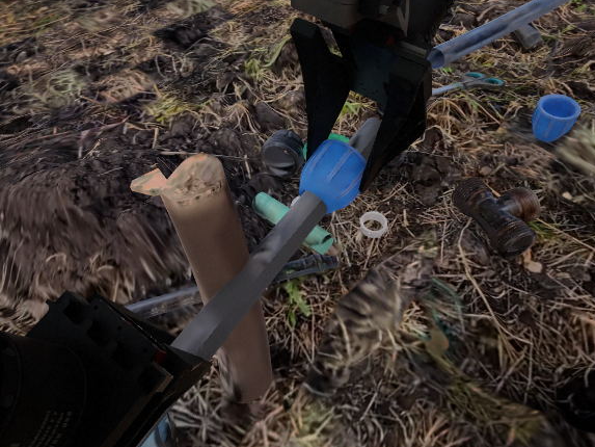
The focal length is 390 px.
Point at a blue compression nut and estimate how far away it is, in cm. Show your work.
Position in the image: (324, 180)
Endpoints: (308, 159), (359, 193)
Apparent size = √((359 - 308)² + (193 - 159)²) = 61 px
Physical size ≈ 5.4 cm
Depth = focal length · physical size / apparent size = 390 · 5.4 / 61 = 34.5 cm
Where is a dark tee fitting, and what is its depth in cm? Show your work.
Position in the image: (501, 211)
Endpoints: (474, 176), (534, 243)
Apparent size = √((534 - 474)² + (243 - 176)²) = 90 px
Physical size ≈ 10.5 cm
Depth = focal length · physical size / apparent size = 390 · 10.5 / 90 = 45.5 cm
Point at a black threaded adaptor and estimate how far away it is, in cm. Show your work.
Position in the image: (296, 145)
Endpoints: (270, 172), (296, 134)
Apparent size = √((296 - 270)² + (172 - 134)²) = 46 px
Physical size ≈ 6.3 cm
Depth = focal length · physical size / apparent size = 390 · 6.3 / 46 = 53.4 cm
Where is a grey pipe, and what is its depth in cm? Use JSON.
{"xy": [226, 301], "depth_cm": 28.3}
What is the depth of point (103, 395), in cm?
18.6
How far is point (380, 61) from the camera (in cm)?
27.6
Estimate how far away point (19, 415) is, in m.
0.14
